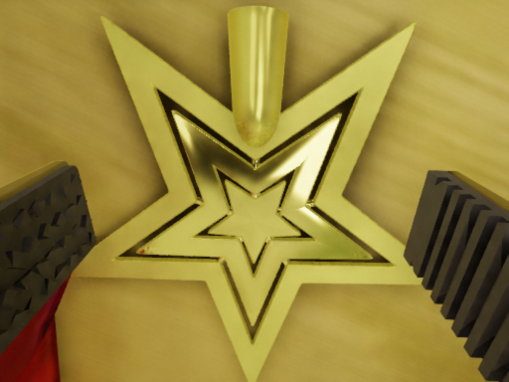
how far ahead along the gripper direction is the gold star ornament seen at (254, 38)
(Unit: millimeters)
About 30 millimeters along the axis.
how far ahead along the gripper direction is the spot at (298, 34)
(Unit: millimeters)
About 49 millimeters along the axis.
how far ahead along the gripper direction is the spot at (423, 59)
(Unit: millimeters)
About 48 millimeters along the axis.
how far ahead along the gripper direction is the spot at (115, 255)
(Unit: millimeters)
About 26 millimeters along the axis.
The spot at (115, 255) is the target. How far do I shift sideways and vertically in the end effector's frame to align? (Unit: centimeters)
To line the gripper up with the spot at (115, 255) in its own frame, it should move 5.3 centimeters to the left and 3.5 centimeters down.
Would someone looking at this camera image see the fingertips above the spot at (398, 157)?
No.
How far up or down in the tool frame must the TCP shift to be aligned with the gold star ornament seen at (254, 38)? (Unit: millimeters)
Move 39 millimeters up.
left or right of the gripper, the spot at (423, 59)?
My answer: right.
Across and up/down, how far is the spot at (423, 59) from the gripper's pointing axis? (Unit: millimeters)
It's 56 millimeters to the right and 33 millimeters up in the gripper's frame.
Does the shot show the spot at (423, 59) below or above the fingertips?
The spot at (423, 59) appears above the fingertips in the shot.
